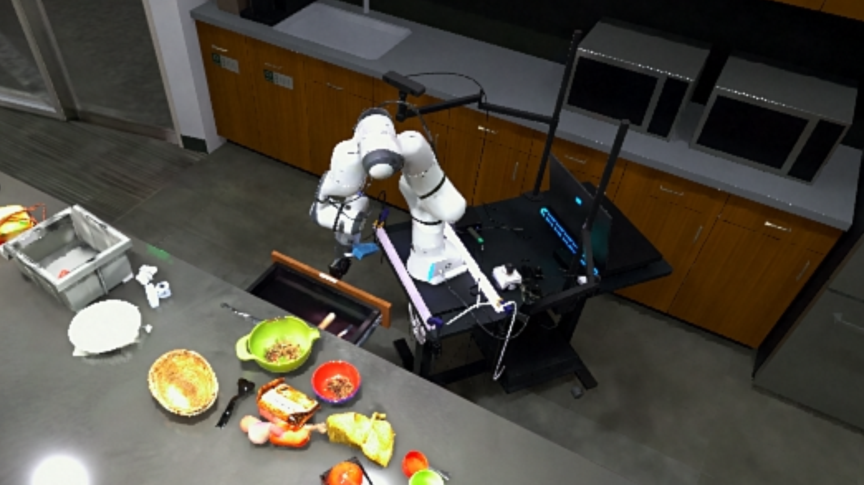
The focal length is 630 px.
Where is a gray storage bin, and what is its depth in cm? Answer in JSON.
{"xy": [105, 268], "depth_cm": 204.9}
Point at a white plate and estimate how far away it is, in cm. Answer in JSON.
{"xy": [108, 321], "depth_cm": 202.6}
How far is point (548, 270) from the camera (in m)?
2.39
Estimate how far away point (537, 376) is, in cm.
289.9
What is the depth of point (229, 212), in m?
3.83
